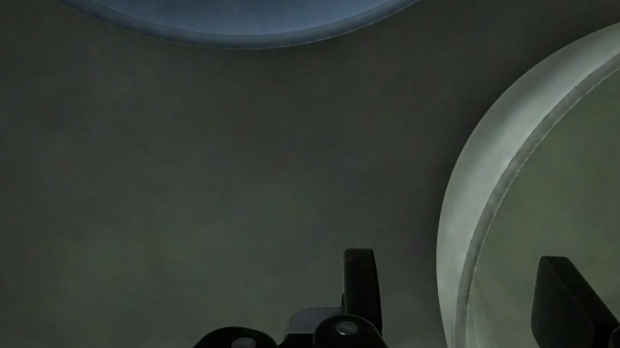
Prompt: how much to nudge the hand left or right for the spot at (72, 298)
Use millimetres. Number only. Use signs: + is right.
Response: -123

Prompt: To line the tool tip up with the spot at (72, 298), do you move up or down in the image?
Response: down

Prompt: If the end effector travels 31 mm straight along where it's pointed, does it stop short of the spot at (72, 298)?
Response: Yes

